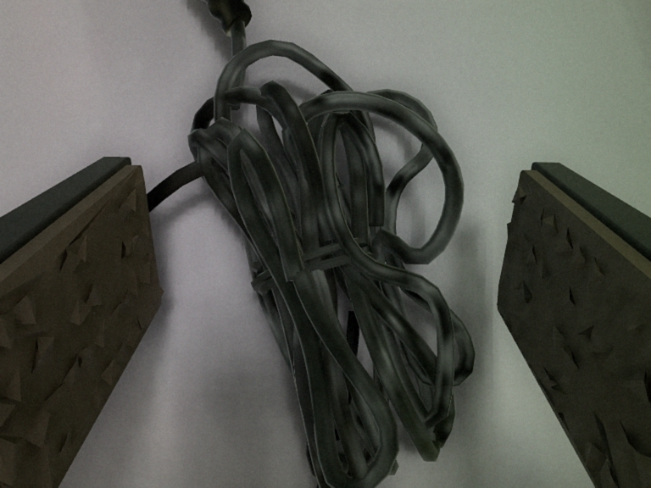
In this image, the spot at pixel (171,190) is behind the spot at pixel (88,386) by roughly 0.027 m.
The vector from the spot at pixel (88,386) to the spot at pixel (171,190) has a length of 0.037 m.
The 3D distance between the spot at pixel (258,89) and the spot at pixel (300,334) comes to 0.042 m.
